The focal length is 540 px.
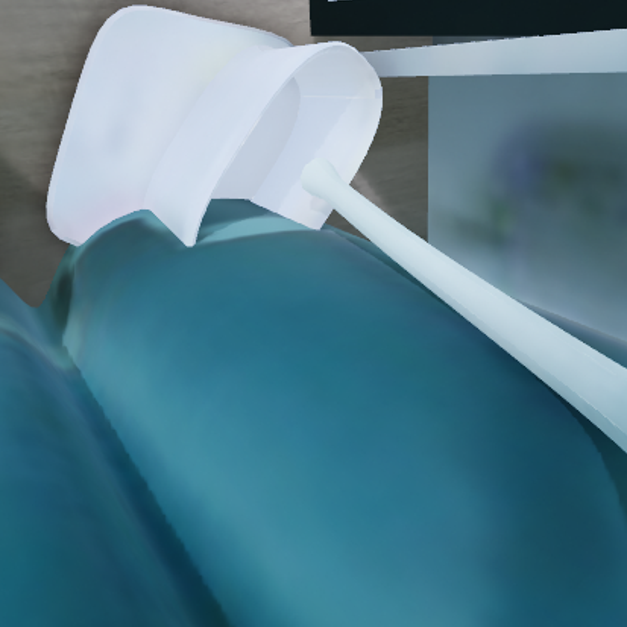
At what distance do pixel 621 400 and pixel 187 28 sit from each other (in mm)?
206

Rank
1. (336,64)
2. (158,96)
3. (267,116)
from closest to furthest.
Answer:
(336,64) < (158,96) < (267,116)

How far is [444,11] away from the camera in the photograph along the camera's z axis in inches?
7.04

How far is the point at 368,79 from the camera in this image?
0.183 metres

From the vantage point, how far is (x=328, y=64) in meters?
0.193

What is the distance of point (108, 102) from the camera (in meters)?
0.205

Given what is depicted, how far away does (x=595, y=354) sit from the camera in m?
0.077

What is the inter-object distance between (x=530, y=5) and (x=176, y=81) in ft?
0.422

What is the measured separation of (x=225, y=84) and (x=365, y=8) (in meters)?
0.062

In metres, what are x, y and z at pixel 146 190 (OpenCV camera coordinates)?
(-0.068, -0.050, 0.222)

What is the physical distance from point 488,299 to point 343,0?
172mm

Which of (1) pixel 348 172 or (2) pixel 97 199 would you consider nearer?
(1) pixel 348 172

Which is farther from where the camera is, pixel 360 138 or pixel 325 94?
pixel 325 94

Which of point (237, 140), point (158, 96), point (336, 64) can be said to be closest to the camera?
point (237, 140)

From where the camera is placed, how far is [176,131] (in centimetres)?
21.8

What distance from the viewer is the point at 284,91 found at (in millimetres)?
234

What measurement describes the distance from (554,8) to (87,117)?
0.527 feet

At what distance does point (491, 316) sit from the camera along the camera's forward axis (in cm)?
9.9

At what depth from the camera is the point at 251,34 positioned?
0.725 ft

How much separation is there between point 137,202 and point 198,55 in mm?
62

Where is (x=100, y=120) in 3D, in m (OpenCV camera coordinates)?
(-0.080, -0.073, 0.206)

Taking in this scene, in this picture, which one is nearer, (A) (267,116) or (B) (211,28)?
(B) (211,28)

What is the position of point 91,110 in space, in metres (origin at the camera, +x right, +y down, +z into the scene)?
(-0.083, -0.076, 0.204)
